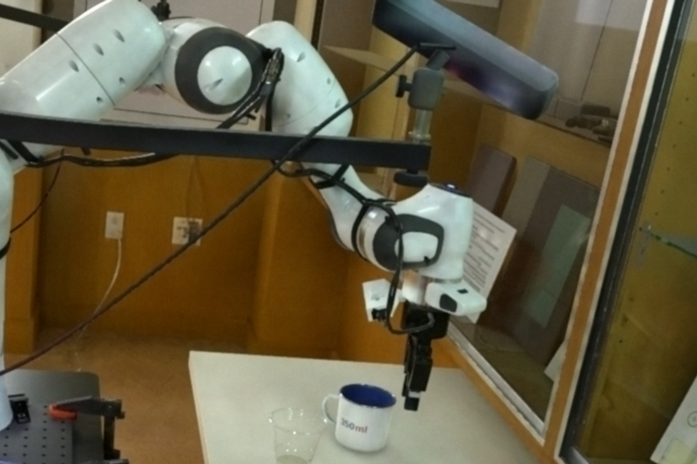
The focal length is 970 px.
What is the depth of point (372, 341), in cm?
353.6
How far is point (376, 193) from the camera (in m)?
1.499
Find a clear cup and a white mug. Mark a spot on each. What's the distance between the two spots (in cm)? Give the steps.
Clear cup: pixel (298, 439), depth: about 151.8 cm
White mug: pixel (357, 407), depth: about 161.9 cm
Difference across the image: about 10.9 cm
Depth difference = 161.9 - 151.8 = 10.1 cm
Total distance = sqrt(difference across the image^2 + depth difference^2) = sqrt(10.9^2 + 10.1^2) = 14.9 cm
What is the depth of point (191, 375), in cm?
191.3
